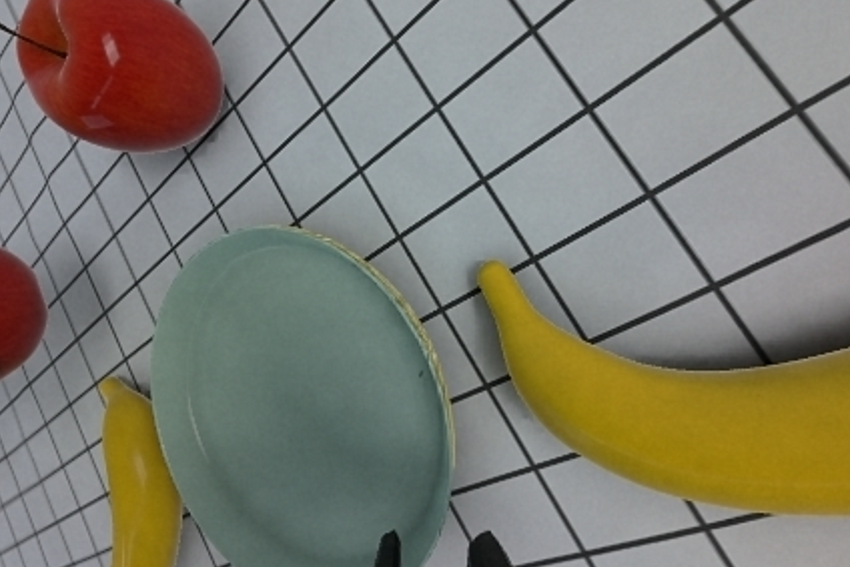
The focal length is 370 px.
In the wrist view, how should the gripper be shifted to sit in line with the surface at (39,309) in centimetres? Shift it 19.7 cm left and 4.8 cm up.
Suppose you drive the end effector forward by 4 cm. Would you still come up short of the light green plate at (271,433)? Yep.
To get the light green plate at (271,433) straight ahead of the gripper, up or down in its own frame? In the tool frame, pointing straight at the light green plate at (271,433) requires the gripper to move down.
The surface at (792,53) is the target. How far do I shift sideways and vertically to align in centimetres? Translate 11.9 cm right and 15.3 cm up.
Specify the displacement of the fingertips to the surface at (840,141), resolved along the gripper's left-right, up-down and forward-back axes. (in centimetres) Should be 13.2 cm right, 12.4 cm up and 2.2 cm forward.
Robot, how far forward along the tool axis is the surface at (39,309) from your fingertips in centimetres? The surface at (39,309): 8.7 cm.
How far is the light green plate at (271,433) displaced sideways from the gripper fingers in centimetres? Looks like 8.3 cm left.
